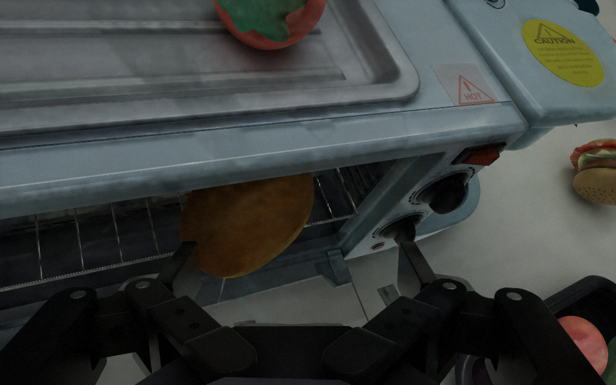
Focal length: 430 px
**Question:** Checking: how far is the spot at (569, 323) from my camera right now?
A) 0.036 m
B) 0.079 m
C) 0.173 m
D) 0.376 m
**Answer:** D)

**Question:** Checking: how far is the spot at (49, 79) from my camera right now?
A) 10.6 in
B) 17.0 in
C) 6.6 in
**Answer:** C)

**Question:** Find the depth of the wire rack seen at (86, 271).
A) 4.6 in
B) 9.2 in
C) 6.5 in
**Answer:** B)

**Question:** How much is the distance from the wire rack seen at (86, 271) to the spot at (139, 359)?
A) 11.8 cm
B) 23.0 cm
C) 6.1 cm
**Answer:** A)

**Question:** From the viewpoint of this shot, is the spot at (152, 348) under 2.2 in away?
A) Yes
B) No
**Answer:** B)

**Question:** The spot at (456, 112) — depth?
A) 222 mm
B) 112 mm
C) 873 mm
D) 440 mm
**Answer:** A)

